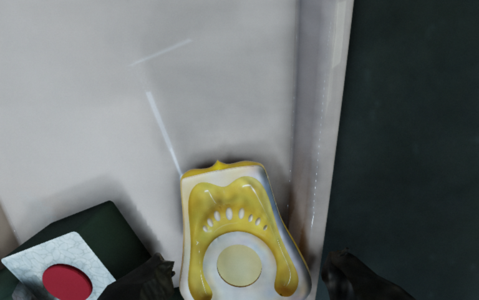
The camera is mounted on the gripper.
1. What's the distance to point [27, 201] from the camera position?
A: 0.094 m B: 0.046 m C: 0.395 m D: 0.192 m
A
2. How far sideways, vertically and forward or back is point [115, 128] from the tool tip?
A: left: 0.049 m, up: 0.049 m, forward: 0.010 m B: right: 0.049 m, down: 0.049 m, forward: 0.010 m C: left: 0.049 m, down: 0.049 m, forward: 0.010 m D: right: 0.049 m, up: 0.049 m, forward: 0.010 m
A
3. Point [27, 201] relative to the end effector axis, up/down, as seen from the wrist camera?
up: 0.015 m
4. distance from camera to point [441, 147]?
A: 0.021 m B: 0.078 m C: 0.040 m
B
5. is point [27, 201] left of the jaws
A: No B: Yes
B
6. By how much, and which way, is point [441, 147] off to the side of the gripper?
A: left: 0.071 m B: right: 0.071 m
B
